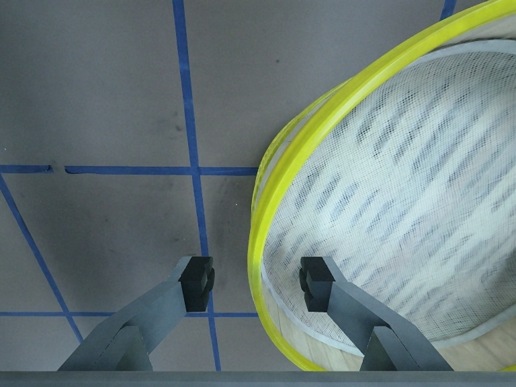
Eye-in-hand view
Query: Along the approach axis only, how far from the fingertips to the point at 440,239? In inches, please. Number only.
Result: 1.2
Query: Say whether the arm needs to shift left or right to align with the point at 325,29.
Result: right
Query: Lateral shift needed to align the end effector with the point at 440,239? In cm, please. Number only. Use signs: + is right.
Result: +13.4
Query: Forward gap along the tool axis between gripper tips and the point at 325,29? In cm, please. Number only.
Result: 11.9
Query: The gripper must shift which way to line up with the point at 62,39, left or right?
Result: left
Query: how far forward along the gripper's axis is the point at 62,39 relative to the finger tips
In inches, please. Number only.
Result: 4.7
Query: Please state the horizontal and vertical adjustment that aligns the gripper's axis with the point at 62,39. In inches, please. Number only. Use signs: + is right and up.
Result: -7.3, +6.1
